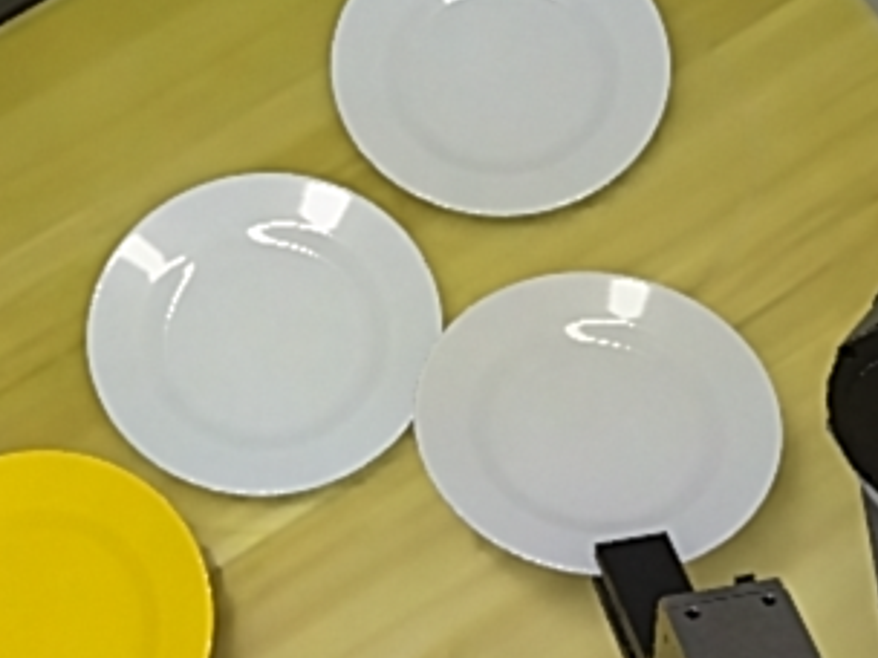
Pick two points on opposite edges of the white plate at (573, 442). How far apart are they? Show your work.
Real span ≈ 14.3 cm
Edges: (418, 444), (776, 397)
Apparent span = √((776 − 418)² + (444 − 397)²) = 361 px
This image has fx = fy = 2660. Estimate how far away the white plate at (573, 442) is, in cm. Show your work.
Depth = focal length × real span ÷ apparent span = 2660 × 14.3 ÷ 361 = 105.4 cm
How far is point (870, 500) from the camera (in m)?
0.667
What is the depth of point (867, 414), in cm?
64.8
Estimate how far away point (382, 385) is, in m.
1.082
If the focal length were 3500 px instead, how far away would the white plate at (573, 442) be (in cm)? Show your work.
Depth = focal length × real span ÷ apparent span = 3500 × 14.3 ÷ 361 = 138.6 cm
